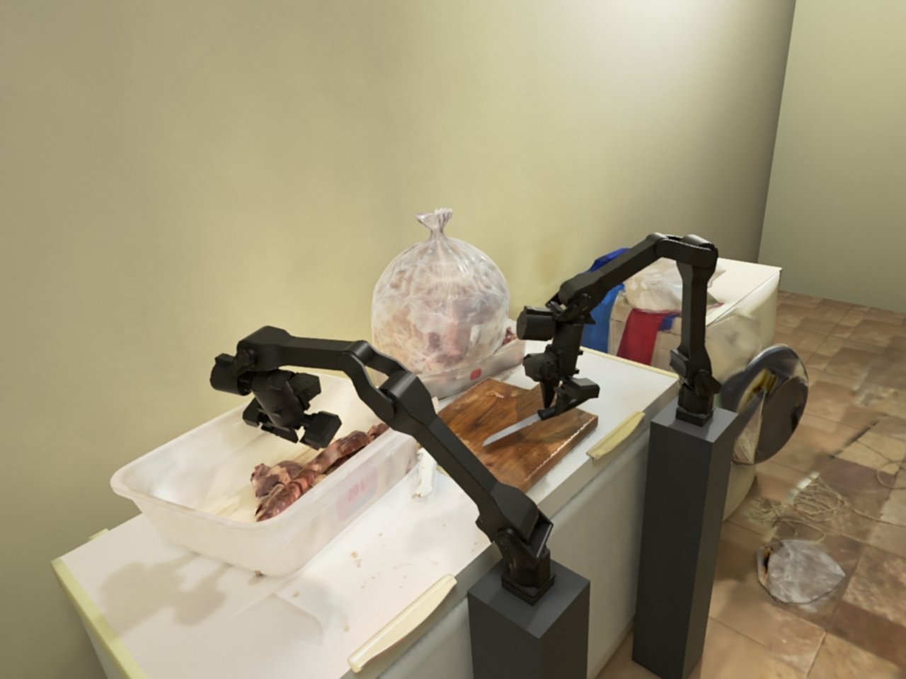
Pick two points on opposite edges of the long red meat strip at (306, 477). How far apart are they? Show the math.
Physical span ≈ 24.2 cm
Endpoints: (264, 511), (365, 432)
Span in pixels = sqrt((365 - 264)^2 + (511 - 432)^2) = 128 px
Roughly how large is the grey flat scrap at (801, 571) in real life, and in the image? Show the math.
Physical span ≈ 25.6 cm
Endpoints: (758, 571), (843, 571)
Span in pixels = 843 - 758 = 85 px
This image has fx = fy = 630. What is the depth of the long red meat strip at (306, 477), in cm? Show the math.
Depth = focal length * physical span / span in pixels = 630 * 24.2 / 128 = 119.1 cm
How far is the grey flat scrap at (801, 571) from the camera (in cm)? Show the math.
Depth = focal length * physical span / span in pixels = 630 * 25.6 / 85 = 189.7 cm
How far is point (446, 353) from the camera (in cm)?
141.8
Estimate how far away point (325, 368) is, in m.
0.96
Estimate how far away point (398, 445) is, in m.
1.21
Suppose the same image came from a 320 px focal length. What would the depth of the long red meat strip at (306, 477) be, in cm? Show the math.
Depth = focal length * physical span / span in pixels = 320 * 24.2 / 128 = 60.5 cm
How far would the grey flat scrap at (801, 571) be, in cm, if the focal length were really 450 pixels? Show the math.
Depth = focal length * physical span / span in pixels = 450 * 25.6 / 85 = 135.5 cm
